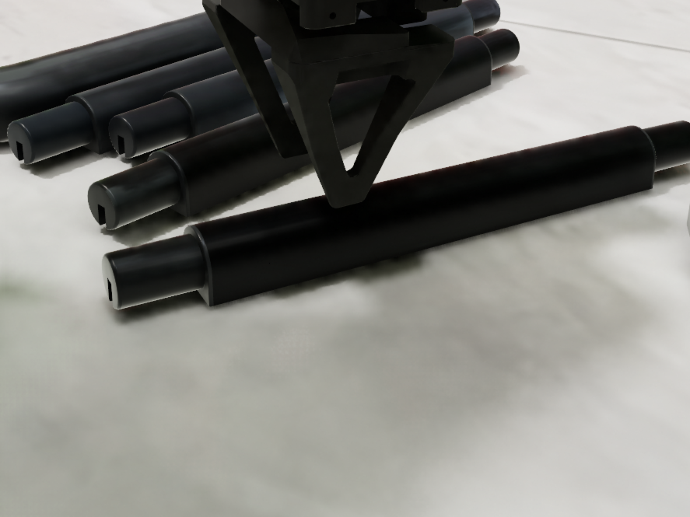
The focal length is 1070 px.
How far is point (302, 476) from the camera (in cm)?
33.0
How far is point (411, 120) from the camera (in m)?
0.580
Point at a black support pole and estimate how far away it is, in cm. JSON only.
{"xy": [329, 232], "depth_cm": 42.7}
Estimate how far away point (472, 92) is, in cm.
62.0
